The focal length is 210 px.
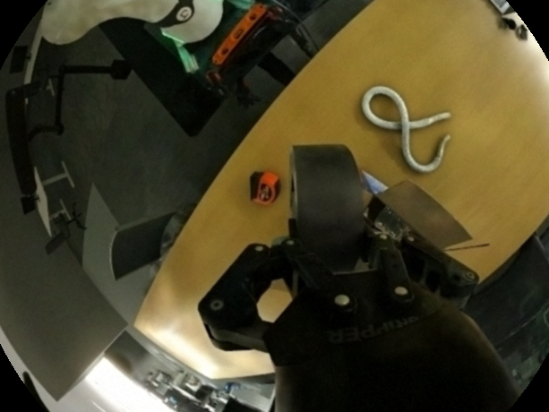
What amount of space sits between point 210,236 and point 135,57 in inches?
28.25

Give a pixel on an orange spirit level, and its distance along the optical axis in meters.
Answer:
(245,22), 0.371 meters

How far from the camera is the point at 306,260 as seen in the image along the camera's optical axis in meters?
0.096

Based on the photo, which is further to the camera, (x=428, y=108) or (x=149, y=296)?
(x=149, y=296)

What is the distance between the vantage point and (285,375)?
4.8 centimetres

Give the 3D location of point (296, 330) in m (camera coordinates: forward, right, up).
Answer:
(0.066, 0.008, -0.044)

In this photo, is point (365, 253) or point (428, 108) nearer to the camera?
point (365, 253)

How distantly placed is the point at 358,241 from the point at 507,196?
68.0 centimetres

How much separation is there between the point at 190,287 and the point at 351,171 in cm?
95.1

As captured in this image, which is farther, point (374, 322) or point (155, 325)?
point (155, 325)

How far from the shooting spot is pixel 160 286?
0.981m

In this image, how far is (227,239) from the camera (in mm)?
701

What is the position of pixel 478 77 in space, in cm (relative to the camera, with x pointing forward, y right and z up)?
(29.2, 52.8, 33.5)

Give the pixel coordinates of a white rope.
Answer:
(405, 135)

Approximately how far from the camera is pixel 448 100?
1.164 feet

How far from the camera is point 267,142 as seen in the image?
1.773 feet

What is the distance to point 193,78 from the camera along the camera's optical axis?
489mm

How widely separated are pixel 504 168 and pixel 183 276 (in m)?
1.268

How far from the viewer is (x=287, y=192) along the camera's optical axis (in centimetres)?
57.5
